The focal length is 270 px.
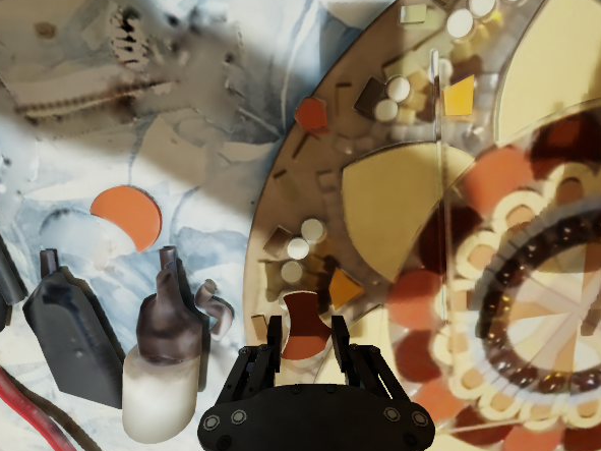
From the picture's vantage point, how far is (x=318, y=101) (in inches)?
6.78

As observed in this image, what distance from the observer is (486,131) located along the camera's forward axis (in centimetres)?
18.3

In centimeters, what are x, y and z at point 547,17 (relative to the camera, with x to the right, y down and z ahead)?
(14.7, -12.4, 16.6)

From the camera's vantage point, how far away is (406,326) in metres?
0.214

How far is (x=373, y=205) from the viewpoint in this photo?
18.8 cm

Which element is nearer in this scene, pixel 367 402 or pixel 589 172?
pixel 367 402

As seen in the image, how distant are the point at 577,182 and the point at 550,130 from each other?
43 mm

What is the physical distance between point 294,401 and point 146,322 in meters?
0.125

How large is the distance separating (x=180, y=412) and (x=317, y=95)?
0.239 m

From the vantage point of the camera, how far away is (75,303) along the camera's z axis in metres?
0.195

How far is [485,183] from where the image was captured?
0.626ft

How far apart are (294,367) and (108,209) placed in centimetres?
18.5

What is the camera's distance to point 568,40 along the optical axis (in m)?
0.170

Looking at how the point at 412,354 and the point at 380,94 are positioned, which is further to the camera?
the point at 412,354

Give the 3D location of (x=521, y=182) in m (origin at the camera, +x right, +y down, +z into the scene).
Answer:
(0.153, -0.030, 0.191)

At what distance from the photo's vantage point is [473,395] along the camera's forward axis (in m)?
0.230

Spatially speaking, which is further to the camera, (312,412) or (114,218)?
(114,218)
